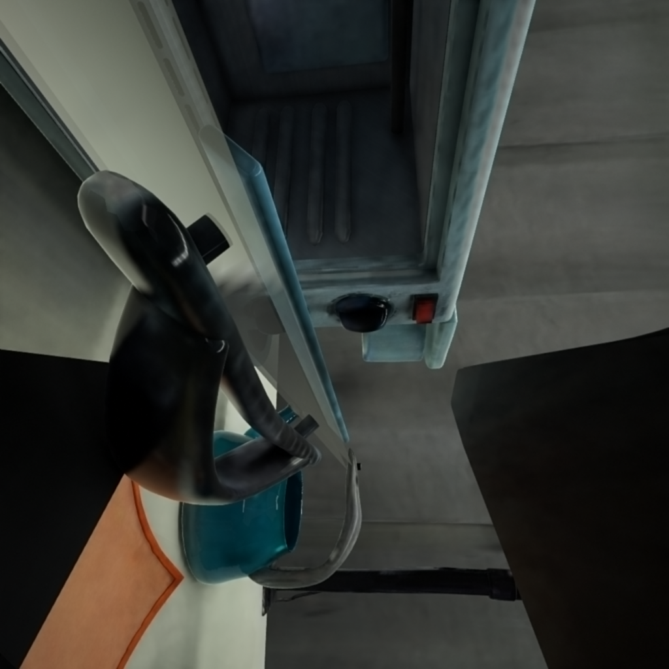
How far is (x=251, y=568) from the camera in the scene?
0.352 m

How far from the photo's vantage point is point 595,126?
109.2 centimetres

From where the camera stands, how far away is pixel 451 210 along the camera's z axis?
20.8 cm

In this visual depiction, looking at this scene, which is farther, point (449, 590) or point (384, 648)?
point (384, 648)

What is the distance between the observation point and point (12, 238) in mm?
193

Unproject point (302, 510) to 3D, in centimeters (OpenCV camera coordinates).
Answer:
(-5.1, 28.1, 72.1)

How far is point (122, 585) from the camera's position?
0.827ft

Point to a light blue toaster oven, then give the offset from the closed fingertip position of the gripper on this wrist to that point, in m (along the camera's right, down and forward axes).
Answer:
(187, 106), offset (-0.008, -0.036, -0.064)

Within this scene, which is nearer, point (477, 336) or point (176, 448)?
point (176, 448)

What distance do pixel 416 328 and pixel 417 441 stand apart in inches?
17.26

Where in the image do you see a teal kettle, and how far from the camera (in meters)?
(274, 530), 0.347 meters

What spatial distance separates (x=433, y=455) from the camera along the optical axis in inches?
28.91

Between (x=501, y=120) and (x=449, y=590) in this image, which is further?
(x=449, y=590)

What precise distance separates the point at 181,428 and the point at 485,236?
1034 millimetres

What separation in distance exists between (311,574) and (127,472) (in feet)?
1.015

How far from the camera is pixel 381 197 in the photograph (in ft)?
0.950

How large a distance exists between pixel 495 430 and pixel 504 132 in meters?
1.219

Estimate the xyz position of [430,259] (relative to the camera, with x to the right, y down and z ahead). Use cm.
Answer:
(5.5, -4.3, 25.8)

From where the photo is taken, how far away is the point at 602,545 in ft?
0.177
